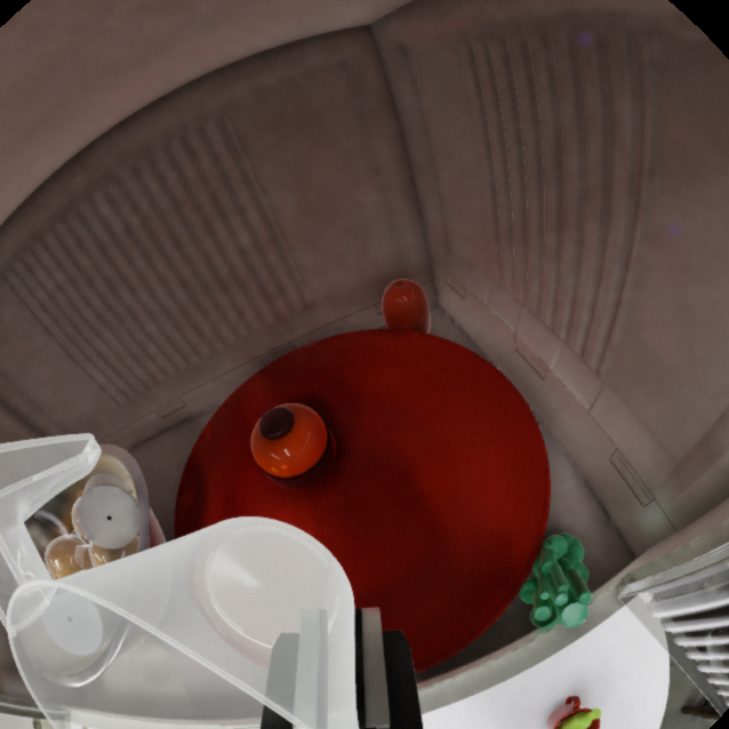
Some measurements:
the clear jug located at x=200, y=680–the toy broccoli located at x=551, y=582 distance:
0.141 meters
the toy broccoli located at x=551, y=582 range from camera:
0.107 meters
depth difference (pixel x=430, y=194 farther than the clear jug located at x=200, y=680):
0.164 meters
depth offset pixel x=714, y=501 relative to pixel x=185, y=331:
-0.187 meters
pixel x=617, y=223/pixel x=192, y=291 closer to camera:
pixel x=617, y=223
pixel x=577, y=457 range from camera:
0.183 meters
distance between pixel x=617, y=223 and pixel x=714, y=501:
0.115 meters
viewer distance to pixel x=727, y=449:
0.070 meters
